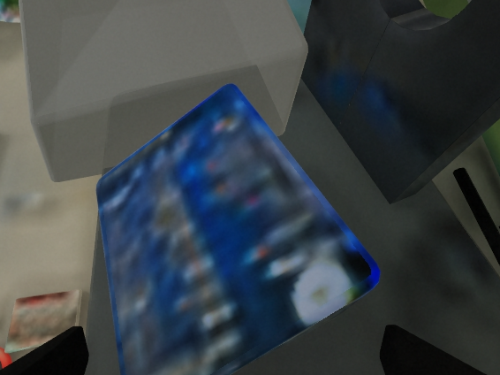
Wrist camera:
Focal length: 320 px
> Starting from the current fingertip position, how should the arm move in the gripper frame to reach the point at 455,139? No need to be exact.
right by 8cm / up by 6cm / forward by 3cm
> Relative to the gripper's current aim, how far over and up or down is the point at 250,205? No need to be exact.
right by 1cm / up by 4cm
> tool tip to the point at 416,104, in tool frame
No need to be exact.
right by 7cm / up by 7cm / forward by 5cm
